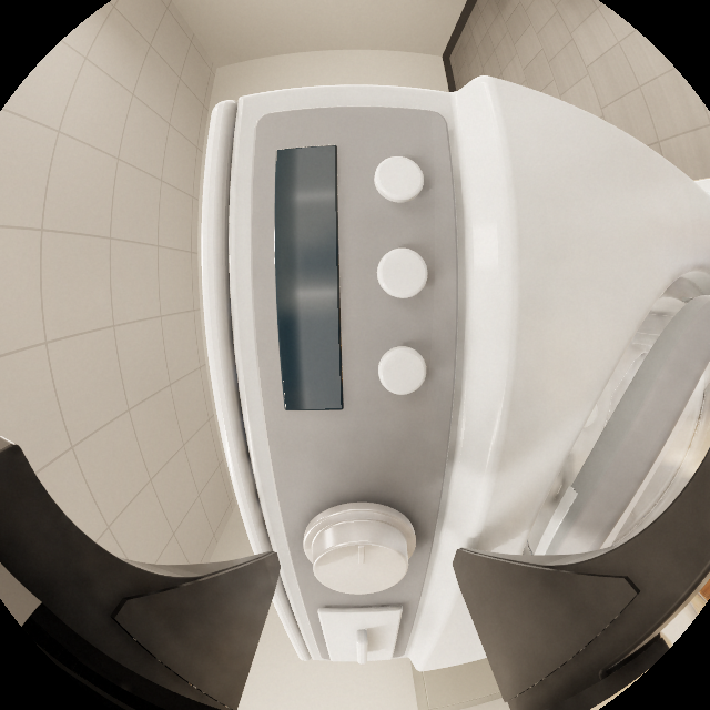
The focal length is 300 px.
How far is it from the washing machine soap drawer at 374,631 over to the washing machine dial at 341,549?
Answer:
About 114 mm.
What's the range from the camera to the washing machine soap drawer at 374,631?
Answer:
About 131 mm.
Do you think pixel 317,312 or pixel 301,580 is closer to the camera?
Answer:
Pixel 317,312.
